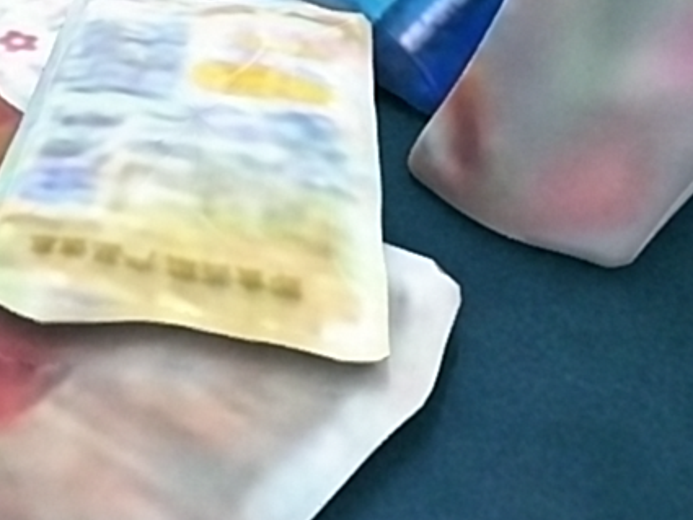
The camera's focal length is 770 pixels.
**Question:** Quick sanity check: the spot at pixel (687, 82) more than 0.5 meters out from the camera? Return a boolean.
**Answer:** false

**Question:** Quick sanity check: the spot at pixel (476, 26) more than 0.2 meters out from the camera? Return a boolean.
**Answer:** true

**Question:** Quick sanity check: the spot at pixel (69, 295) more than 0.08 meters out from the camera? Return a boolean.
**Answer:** true

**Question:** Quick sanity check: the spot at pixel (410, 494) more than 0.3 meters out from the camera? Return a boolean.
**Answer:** false

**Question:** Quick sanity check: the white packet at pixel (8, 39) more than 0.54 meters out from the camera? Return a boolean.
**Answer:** false

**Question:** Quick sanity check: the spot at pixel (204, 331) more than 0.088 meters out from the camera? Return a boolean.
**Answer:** true

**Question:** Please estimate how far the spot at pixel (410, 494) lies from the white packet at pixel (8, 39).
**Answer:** 0.172 meters

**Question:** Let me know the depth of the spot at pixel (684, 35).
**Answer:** 0.180 meters

